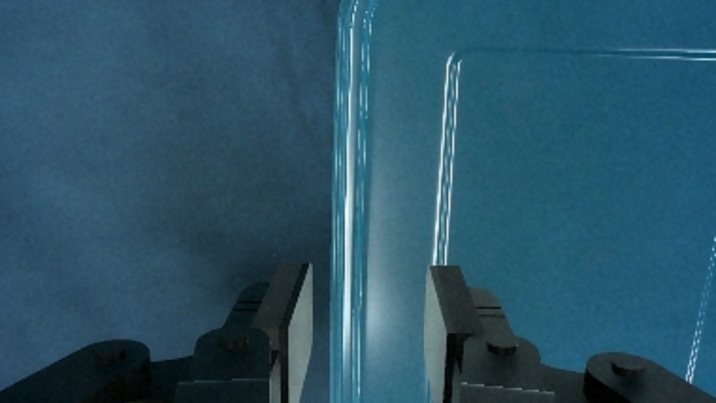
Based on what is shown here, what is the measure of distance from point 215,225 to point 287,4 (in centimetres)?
5.3

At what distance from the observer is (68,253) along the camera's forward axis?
0.546 ft

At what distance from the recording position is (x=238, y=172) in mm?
160

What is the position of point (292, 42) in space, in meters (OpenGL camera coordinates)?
(-0.014, 0.034, -0.152)

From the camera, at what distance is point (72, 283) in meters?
0.169

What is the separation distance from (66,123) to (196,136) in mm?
29

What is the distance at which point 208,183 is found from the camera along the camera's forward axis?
0.161 meters

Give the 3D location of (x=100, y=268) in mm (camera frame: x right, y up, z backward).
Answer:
(-62, -16, -167)

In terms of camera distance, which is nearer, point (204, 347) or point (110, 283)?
point (204, 347)

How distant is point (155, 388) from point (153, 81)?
0.243 ft

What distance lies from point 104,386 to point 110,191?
0.238 feet

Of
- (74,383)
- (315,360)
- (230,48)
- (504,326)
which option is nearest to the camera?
(74,383)

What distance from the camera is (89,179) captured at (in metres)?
0.161

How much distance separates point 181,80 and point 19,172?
44 millimetres

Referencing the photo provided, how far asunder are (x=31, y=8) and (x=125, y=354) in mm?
85

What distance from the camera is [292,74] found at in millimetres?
154

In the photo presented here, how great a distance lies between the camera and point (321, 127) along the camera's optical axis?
15.7 cm

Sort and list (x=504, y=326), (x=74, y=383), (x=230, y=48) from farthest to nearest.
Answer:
(x=230, y=48) > (x=504, y=326) > (x=74, y=383)

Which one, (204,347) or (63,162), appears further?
(63,162)

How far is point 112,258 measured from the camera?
167mm

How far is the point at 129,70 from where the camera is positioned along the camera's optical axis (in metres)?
0.154

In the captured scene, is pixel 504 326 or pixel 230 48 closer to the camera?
pixel 504 326

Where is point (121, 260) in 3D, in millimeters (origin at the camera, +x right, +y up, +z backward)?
(-57, -14, -167)
